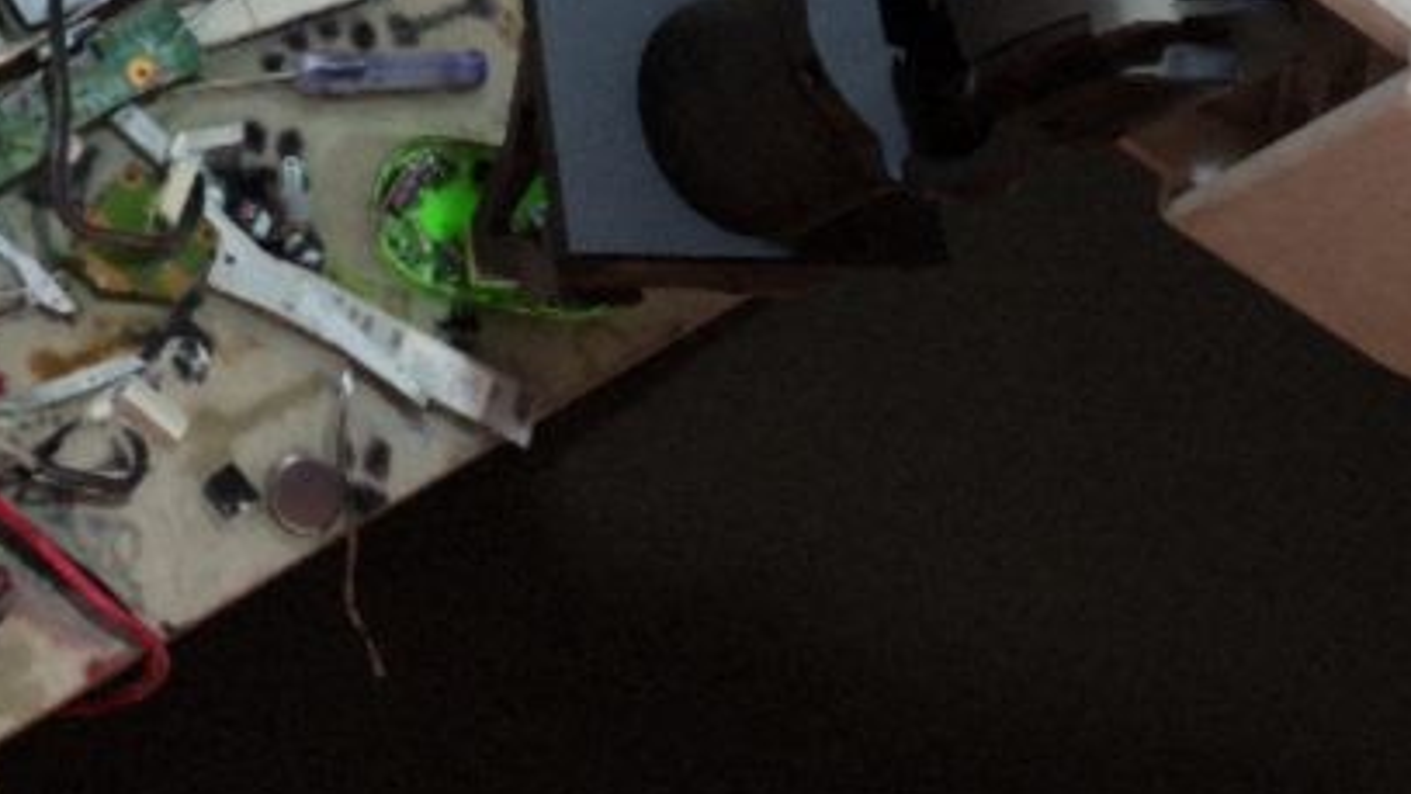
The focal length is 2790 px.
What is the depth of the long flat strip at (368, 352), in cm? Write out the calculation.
Physical size ≈ 4.0 cm
Endpoints: (301, 298), (426, 398)
Apparent size = √((426 − 301)² + (398 − 298)²) = 160 px
Distance = focal length × physical size / apparent size = 2790 × 4.0 / 160 = 69.8 cm
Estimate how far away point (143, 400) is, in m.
0.663
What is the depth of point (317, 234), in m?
0.704
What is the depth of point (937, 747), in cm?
164.4
